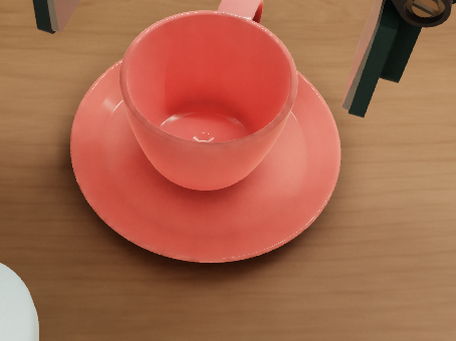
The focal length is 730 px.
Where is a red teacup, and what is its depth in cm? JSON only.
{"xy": [235, 76], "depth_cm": 27.3}
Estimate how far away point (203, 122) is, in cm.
27.9
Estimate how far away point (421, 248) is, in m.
0.256
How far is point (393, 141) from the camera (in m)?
0.282
